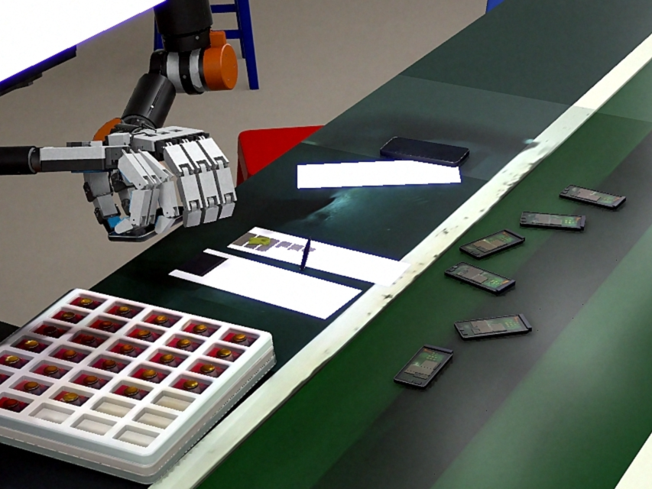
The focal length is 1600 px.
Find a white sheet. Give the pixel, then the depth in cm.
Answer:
[331,298], 263.1 cm

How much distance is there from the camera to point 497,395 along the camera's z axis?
7.773ft

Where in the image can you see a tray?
(36, 449)

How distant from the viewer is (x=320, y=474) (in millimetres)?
2191

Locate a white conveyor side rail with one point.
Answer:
(241, 425)

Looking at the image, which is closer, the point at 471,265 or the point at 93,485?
the point at 93,485

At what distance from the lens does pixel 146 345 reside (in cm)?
240.8

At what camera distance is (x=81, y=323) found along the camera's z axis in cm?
247.0

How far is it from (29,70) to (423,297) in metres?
0.770

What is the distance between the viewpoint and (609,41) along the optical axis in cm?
376.1

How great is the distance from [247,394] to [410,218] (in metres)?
0.660

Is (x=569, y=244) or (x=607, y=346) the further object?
(x=569, y=244)

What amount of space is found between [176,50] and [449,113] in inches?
25.44

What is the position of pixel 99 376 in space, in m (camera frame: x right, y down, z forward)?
(-0.330, 0.192, 2.336)

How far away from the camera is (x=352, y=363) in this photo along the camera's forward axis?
2.456 metres

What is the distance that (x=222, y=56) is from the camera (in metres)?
3.027

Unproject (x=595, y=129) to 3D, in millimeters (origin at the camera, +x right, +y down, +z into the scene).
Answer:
(552, -236, 3290)

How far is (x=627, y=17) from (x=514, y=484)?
79.67 inches

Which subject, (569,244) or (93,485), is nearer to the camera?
(93,485)

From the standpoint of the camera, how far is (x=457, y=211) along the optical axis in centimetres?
293.0
